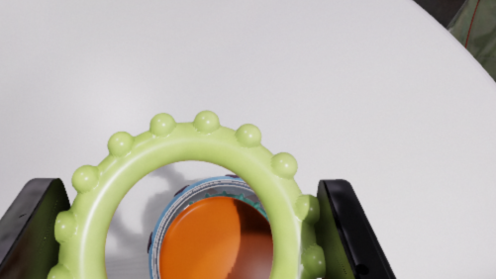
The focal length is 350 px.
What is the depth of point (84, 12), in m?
0.393
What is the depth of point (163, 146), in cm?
9.1
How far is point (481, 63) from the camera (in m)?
1.002
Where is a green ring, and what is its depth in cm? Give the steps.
Location: (289, 217)
Opposite edges: (59, 242), (316, 242)
Apparent size = 316 − 59 = 257 px
True size ≈ 6.1 cm
Distance = focal length × true size / apparent size = 350 × 6.1 / 257 = 8.3 cm
